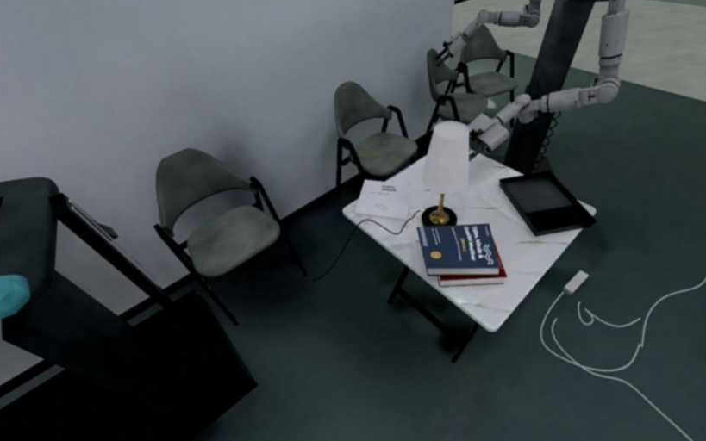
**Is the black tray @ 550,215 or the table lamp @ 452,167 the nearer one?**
the table lamp

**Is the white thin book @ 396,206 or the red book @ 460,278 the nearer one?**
the red book

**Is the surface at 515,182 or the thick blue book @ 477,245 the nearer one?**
the thick blue book @ 477,245

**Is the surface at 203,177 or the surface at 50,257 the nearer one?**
the surface at 50,257

